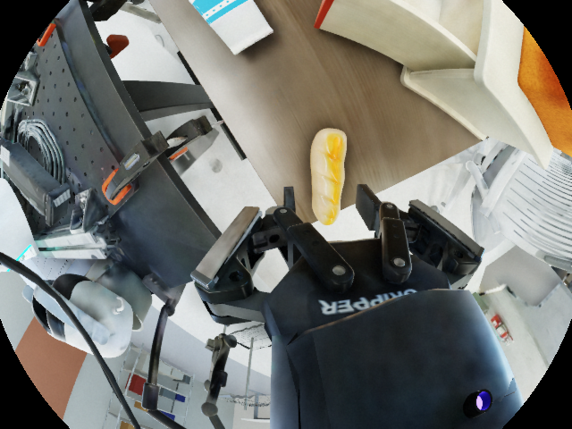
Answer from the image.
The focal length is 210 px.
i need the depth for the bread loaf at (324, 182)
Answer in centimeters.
about 19.1 centimeters
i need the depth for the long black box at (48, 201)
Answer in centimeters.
about 12.4 centimeters
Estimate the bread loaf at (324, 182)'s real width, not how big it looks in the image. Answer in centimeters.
about 3.2 centimeters
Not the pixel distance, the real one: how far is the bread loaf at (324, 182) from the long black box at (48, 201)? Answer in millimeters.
about 308 millimeters
